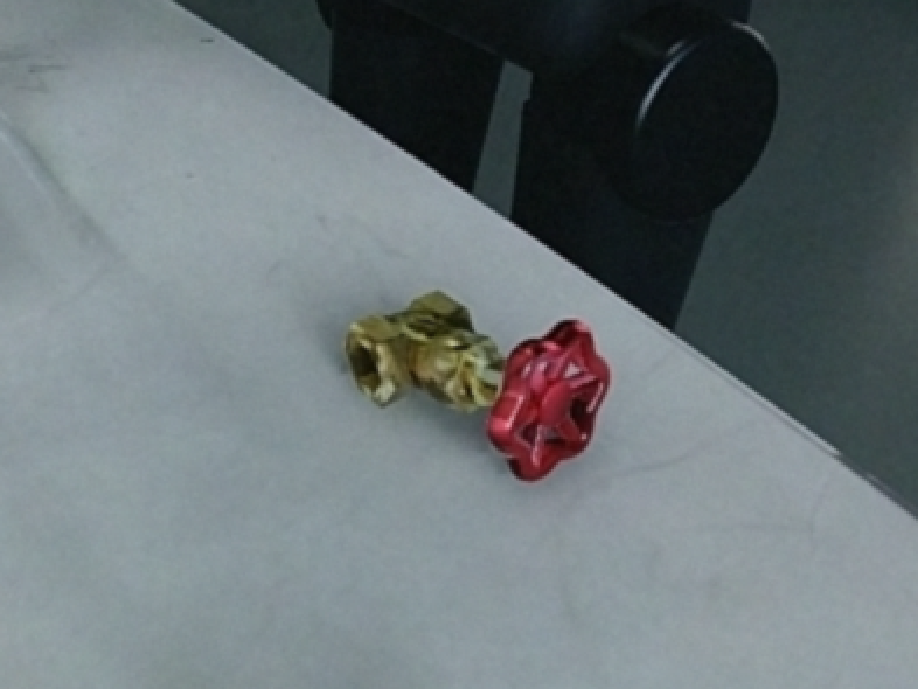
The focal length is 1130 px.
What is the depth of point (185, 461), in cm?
31.5
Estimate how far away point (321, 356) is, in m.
0.365
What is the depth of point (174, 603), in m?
0.271
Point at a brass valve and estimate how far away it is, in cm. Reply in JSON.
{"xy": [440, 370], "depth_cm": 32.7}
